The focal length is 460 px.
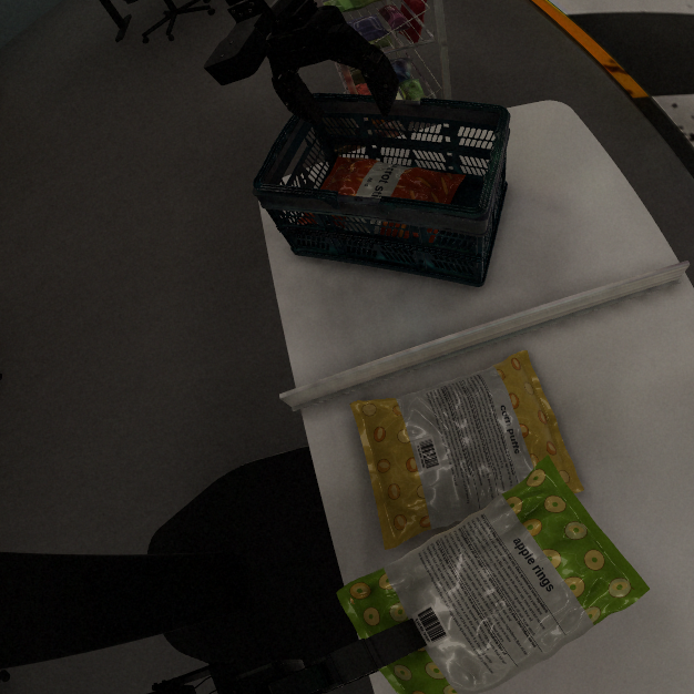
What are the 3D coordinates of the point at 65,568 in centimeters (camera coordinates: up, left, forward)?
(-29.7, 40.6, 51.5)

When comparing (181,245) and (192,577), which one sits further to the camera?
(181,245)

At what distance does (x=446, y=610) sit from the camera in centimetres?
31.2

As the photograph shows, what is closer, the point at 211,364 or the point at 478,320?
the point at 478,320

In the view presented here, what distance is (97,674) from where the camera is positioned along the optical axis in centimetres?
125.0

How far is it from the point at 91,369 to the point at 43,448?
0.420 meters

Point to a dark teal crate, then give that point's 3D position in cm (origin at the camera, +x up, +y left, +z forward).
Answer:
(473,230), at (13.6, -14.3, 50.3)

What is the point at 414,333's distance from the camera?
61.9 cm

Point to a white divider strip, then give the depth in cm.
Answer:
(670, 277), 53.7 cm

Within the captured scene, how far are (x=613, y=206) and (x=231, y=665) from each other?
793mm

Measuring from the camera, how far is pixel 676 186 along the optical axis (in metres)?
1.405

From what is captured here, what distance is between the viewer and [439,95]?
6.023 ft

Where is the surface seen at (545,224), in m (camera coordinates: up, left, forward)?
(0.191, -0.294, 0.634)

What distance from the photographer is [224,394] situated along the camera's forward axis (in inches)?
60.08

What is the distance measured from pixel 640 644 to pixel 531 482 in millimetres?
300

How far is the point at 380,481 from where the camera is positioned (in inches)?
20.58

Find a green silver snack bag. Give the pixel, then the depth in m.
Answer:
(529, 578), 0.305 m

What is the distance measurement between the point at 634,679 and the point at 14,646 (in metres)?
0.764

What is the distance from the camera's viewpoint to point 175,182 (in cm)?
203.6

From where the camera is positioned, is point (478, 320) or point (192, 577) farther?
point (192, 577)
